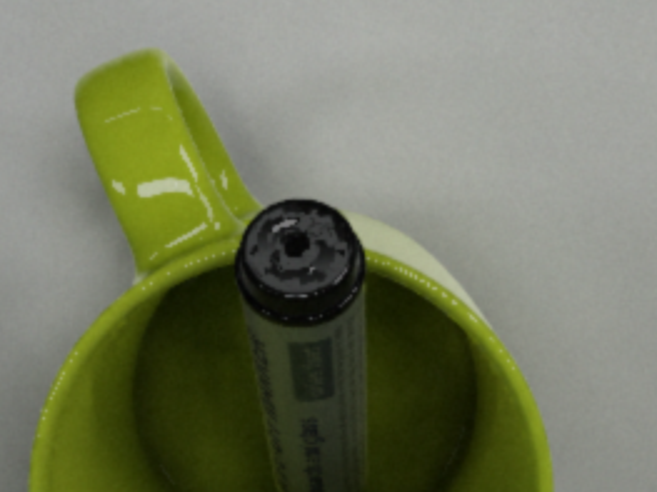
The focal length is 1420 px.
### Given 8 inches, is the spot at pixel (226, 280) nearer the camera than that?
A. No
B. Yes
A. No

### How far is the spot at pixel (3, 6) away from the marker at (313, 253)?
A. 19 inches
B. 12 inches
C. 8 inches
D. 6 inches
D. 6 inches

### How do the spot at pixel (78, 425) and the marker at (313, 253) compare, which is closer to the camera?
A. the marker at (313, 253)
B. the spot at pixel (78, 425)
A. the marker at (313, 253)

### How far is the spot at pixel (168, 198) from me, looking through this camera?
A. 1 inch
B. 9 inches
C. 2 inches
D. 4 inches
B. 9 inches

